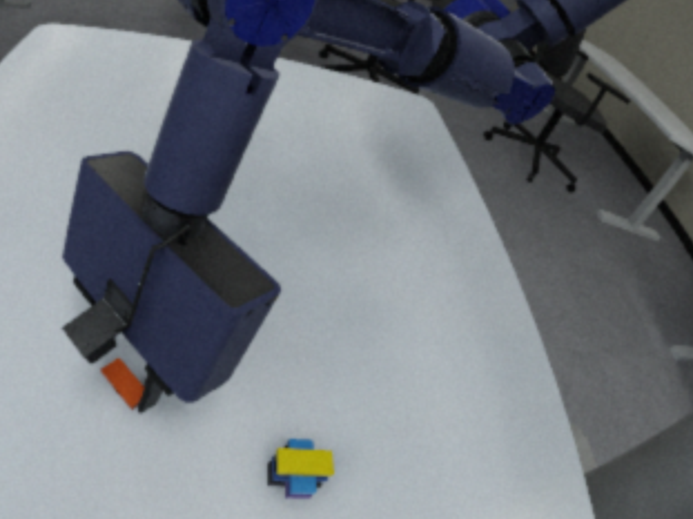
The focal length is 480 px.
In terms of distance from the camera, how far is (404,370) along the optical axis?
0.466 meters

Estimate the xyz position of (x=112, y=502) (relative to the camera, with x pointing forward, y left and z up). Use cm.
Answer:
(28.5, 16.3, -17.6)

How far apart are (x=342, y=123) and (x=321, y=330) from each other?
410 mm

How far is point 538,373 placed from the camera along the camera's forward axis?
53.4cm

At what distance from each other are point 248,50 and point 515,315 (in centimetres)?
48.9

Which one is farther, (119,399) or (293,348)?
(293,348)

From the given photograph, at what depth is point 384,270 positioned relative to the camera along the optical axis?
0.553m

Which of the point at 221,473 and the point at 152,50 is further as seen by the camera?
the point at 152,50

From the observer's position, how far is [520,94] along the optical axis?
0.425 meters

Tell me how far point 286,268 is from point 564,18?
39.9cm

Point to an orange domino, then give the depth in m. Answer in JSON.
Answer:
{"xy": [119, 373], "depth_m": 0.347}

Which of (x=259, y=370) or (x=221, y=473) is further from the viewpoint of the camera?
(x=259, y=370)

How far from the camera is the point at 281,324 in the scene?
451 millimetres

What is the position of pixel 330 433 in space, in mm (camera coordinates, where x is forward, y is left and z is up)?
(392, 11, -148)

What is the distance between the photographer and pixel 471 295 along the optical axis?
582 millimetres

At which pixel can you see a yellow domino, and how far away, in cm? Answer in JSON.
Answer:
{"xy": [286, 462], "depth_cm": 32.5}

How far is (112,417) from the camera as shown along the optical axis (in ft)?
1.074

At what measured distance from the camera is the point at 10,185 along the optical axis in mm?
433

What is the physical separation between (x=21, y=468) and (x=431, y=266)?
1.601 feet
